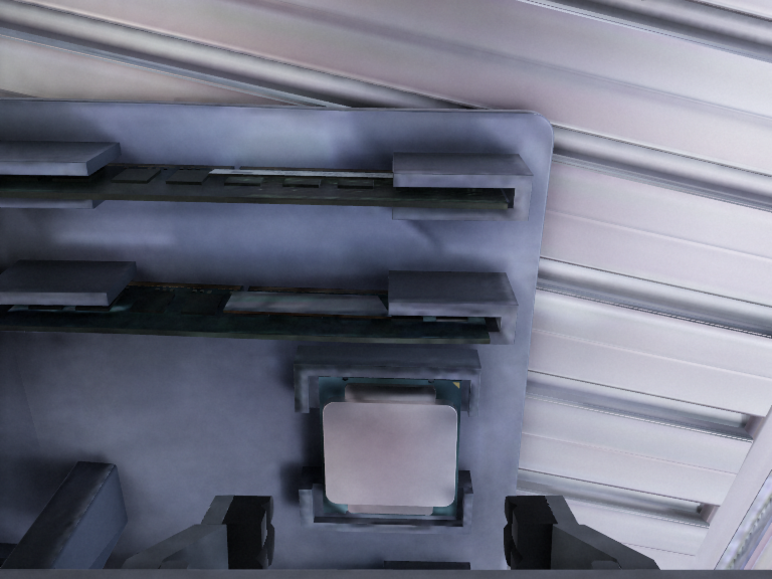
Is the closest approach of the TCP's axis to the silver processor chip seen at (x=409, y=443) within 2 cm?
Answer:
yes
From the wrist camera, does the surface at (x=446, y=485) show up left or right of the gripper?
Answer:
right
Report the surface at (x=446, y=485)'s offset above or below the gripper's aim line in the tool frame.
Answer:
1.1 cm down
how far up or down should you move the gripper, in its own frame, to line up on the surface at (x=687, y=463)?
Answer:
1.3 cm down
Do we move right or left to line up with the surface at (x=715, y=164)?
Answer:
right
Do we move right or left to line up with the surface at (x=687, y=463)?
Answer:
right
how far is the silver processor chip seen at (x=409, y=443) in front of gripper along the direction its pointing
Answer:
3.7 cm
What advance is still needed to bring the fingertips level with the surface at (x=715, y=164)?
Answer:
4.1 cm
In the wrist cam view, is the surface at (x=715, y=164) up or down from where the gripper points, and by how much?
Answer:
9.3 cm up
